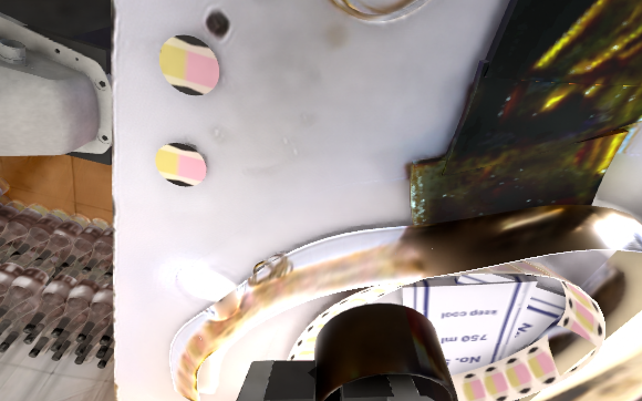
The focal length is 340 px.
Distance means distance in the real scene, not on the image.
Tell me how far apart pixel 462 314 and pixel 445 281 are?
0.029 metres

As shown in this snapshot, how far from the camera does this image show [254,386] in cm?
6.9

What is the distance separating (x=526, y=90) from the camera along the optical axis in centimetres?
13.0

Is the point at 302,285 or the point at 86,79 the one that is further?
the point at 86,79

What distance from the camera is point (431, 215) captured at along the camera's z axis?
16.7 centimetres

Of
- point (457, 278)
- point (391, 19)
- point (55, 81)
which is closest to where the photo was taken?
point (391, 19)

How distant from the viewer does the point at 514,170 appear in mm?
152

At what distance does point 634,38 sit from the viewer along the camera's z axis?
11.8 cm

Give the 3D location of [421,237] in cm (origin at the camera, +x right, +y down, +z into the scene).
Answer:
(4.9, 1.8, 16.7)

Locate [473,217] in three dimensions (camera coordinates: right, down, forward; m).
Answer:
(0.075, 0.008, 0.166)

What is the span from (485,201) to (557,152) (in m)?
0.036

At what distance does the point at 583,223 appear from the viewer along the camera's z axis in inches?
6.04

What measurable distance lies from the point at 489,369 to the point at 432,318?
6.8cm

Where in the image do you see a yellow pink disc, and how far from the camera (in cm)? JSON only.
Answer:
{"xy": [178, 61], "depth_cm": 13.1}

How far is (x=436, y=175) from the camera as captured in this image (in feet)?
0.506

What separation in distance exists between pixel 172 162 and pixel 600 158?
0.626 ft

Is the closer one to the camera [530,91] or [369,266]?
[530,91]

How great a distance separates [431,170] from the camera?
15.3cm
